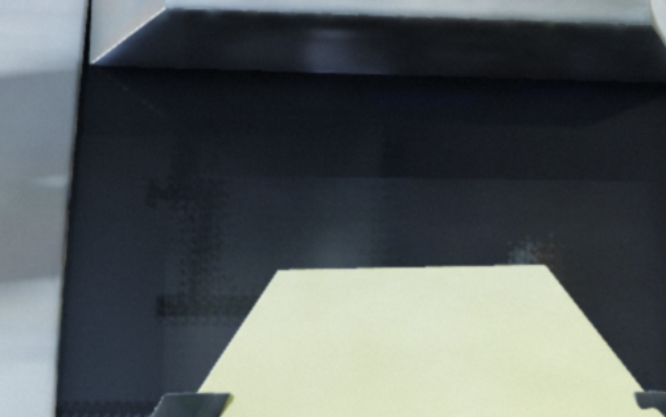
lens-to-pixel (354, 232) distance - 42cm.
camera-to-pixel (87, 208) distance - 42cm.
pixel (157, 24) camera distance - 41cm.
